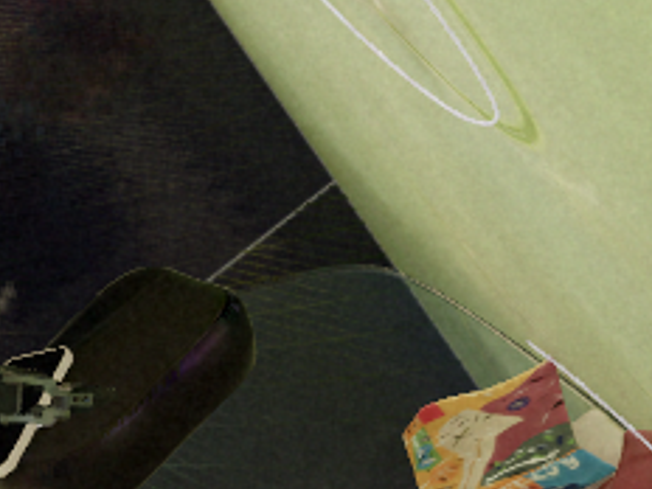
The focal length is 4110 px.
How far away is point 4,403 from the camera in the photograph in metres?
3.20

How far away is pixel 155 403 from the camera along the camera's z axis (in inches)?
147.96

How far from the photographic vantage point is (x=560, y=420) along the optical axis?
3.49 meters

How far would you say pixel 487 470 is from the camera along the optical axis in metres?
3.47

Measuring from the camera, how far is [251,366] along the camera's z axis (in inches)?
151.00

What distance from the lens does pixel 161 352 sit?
379.9cm

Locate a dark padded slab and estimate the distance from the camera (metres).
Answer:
(77, 467), 3.747 metres

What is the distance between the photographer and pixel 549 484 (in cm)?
340.7

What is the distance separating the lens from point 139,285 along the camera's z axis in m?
3.92

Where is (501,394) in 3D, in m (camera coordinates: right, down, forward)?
(0.153, 0.131, 3.572)
